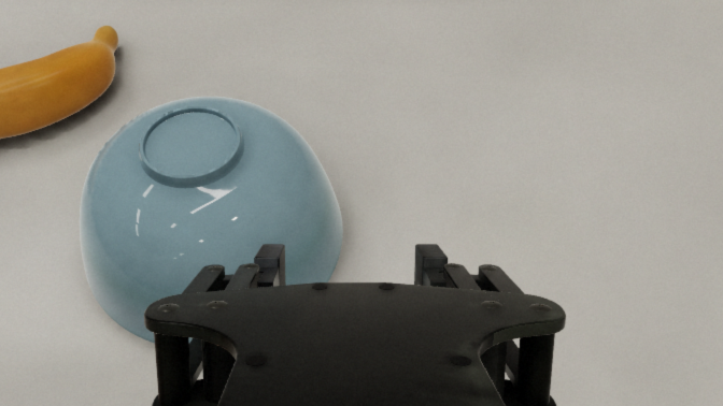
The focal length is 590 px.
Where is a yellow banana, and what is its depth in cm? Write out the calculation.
Pixel: (69, 87)
Opposite edges: (15, 64), (34, 130)
Apparent span = sqrt((34 - 15)**2 + (130 - 64)**2) = 69 px
True span ~ 4.1 cm
Depth = focal length * true span / apparent span = 590 * 4.1 / 69 = 35.1 cm
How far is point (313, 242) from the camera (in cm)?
29.9
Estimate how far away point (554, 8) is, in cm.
47.4
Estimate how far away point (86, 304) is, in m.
0.315
